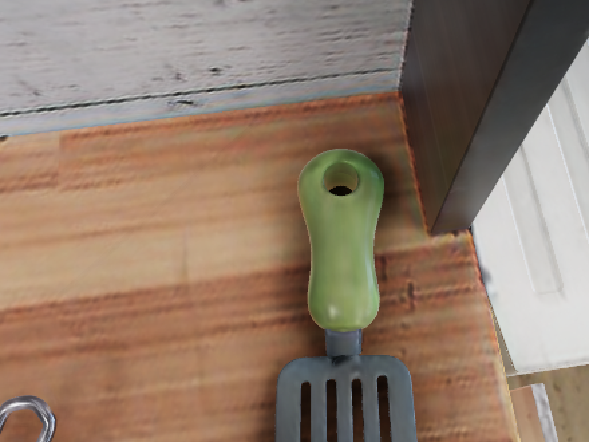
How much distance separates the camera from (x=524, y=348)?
17.2cm

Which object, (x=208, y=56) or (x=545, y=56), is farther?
(x=208, y=56)

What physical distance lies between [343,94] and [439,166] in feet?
0.167

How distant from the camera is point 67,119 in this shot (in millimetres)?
193

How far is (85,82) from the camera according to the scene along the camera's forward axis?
0.570ft

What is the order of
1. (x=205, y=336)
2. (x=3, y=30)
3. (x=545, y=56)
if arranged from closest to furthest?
(x=545, y=56) → (x=3, y=30) → (x=205, y=336)

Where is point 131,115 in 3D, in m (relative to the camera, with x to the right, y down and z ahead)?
(-0.047, -0.031, 0.194)

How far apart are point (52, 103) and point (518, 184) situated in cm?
13.1

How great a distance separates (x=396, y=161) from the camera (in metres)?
0.189

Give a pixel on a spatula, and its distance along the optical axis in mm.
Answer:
[348,298], 161 mm

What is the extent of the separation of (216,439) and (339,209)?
0.207ft

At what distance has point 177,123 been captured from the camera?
0.646 ft

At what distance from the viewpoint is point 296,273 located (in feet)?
0.596

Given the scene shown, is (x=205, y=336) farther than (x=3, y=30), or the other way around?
(x=205, y=336)

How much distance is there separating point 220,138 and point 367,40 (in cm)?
5.4

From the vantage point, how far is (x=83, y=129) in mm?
198

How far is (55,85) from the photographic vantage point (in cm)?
17.4

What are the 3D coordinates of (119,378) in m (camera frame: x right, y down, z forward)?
(-0.043, 0.038, 0.177)
